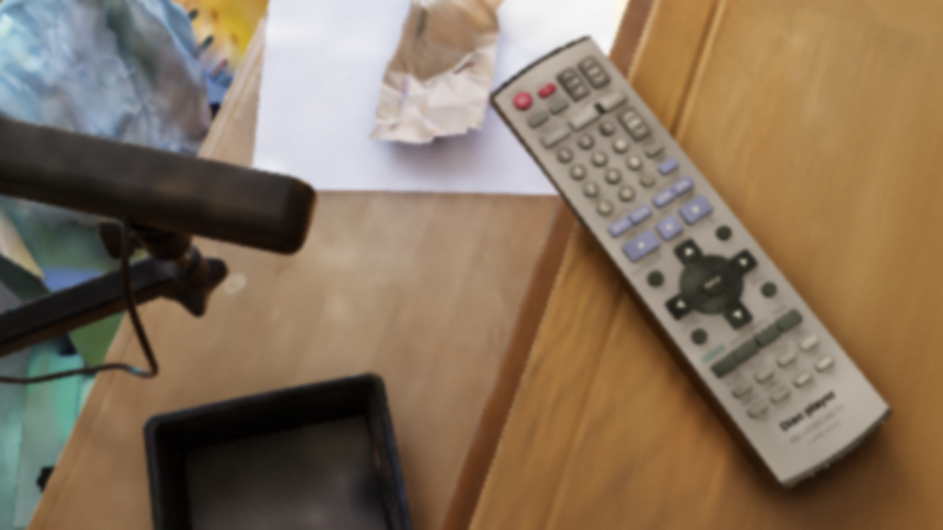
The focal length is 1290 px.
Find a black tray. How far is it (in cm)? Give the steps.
Position in the image: (264, 451)
Edge pixels: (151, 510), (403, 481)
Span in the image = √((403 − 151)² + (510 − 481)²) = 254 px
Real span ≈ 17.1 cm
Distance = focal length × real span / span in the image = 1290 × 17.1 / 254 = 86.8 cm
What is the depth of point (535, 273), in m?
0.580
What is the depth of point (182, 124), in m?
1.102
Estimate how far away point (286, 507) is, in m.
0.909
